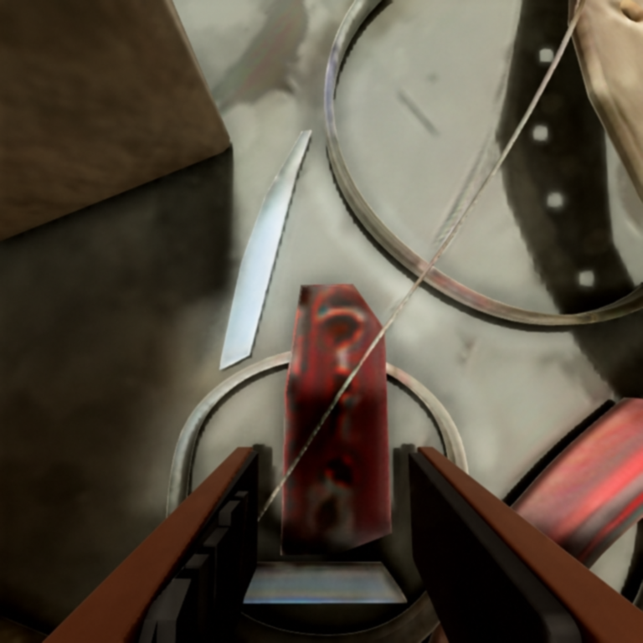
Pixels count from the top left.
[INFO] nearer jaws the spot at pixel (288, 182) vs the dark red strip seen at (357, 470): the dark red strip seen at (357, 470)
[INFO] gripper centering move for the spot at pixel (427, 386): right: 3 centimetres, then up: 3 centimetres
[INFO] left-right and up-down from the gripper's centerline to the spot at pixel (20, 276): left: 11 centimetres, then up: 6 centimetres
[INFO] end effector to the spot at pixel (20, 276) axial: 1 centimetre
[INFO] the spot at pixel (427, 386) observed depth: 7 centimetres
